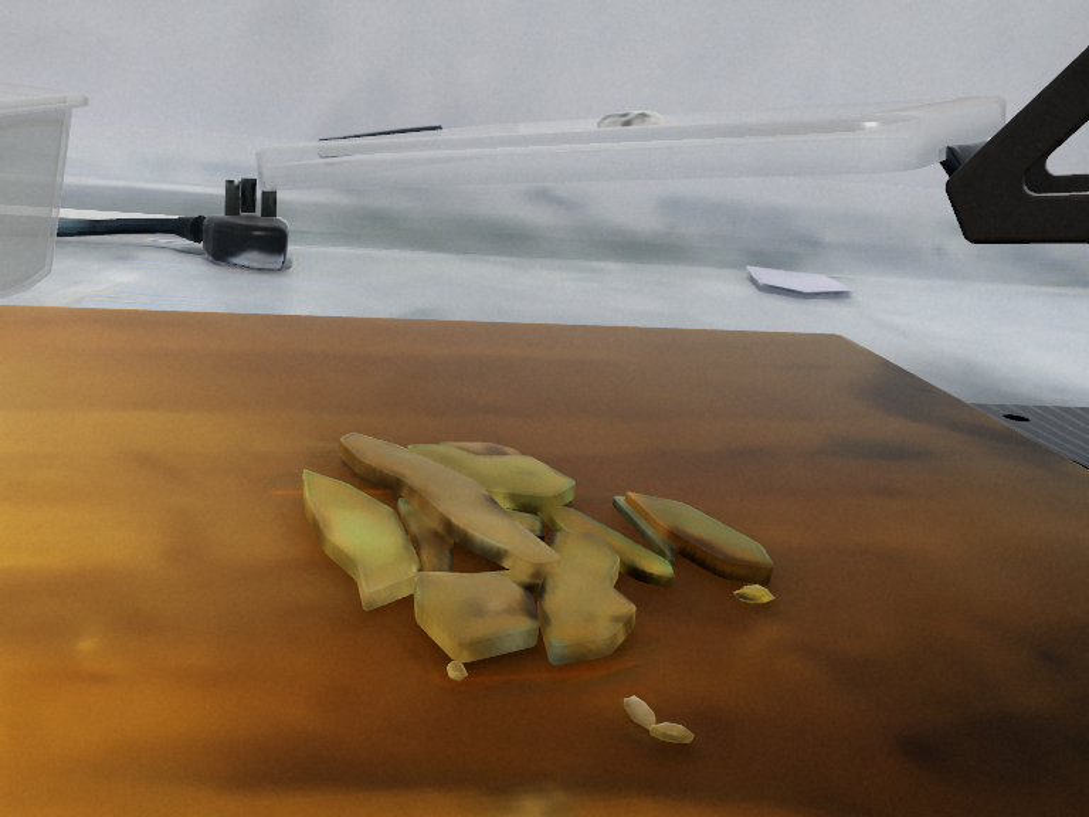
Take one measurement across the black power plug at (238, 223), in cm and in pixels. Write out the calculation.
True size ≈ 4.6 cm
Opposite edges: (181, 223), (287, 223)
Apparent size = 287 - 181 = 106 px
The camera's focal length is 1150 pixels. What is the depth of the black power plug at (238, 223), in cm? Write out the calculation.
Distance = focal length · true size / apparent size = 1150 · 4.6 / 106 = 49.9 cm
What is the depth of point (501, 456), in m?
0.229
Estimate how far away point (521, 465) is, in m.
0.223
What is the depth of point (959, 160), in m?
0.246
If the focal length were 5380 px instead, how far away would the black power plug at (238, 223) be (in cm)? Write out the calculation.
Distance = focal length · true size / apparent size = 5380 · 4.6 / 106 = 233.5 cm
